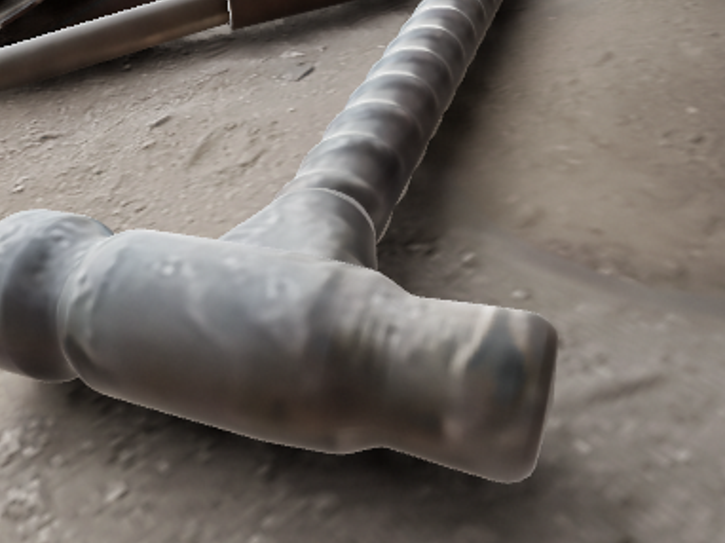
Question: What's the distance from my viewpoint to the surface at 357,420? Use meters. Answer in a sentence.
Answer: The z-distance from the camera to the surface at 357,420 is 0.095 metres.

Question: what is distance between the grey hammer located at 166,304 and the surface at 467,122
Use meters. Answer in a sentence.
Answer: The real-world distance between the grey hammer located at 166,304 and the surface at 467,122 is approximately 0.137 metres.

Question: distance between the surface at 509,534 and the surface at 241,16? Use meters. Answer in a sentence.
Answer: From the surface at 509,534 to the surface at 241,16 it is 0.256 metres.

Question: Estimate the distance from the camera to the grey hammer located at 166,304. Use meters. Answer in a sentence.
Answer: The camera sees the grey hammer located at 166,304 at a depth of 0.101 metres.

